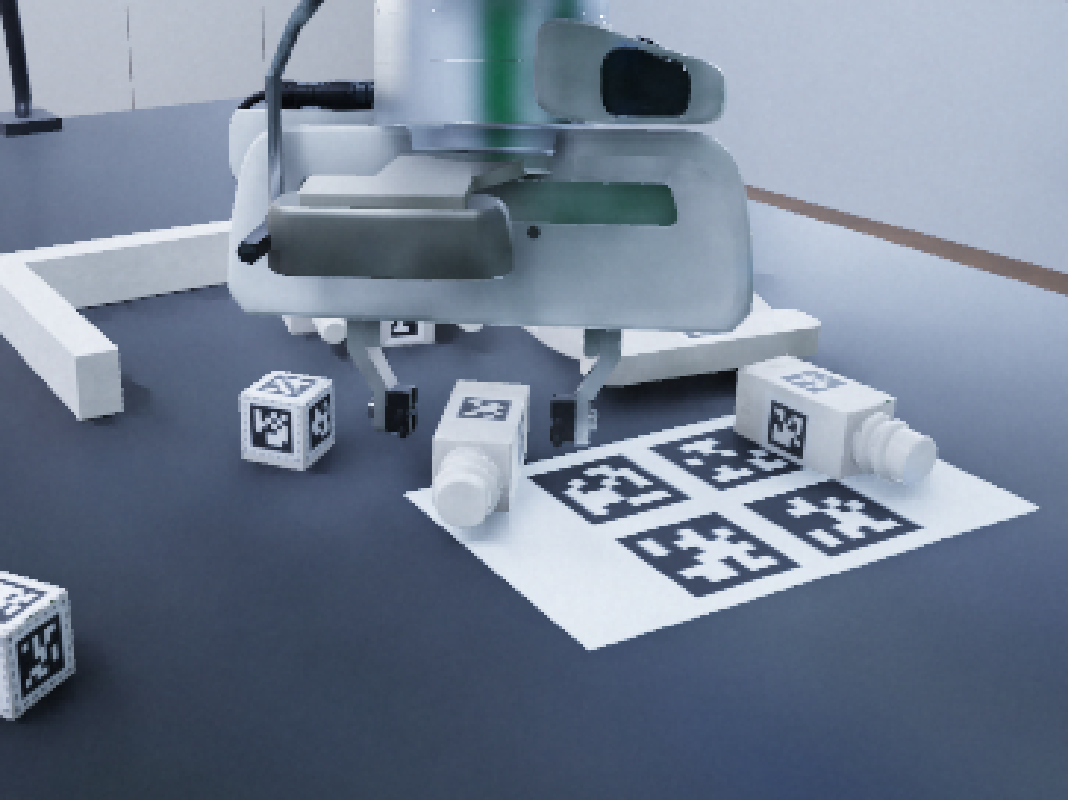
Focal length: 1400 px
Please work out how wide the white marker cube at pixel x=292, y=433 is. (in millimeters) 40 mm.
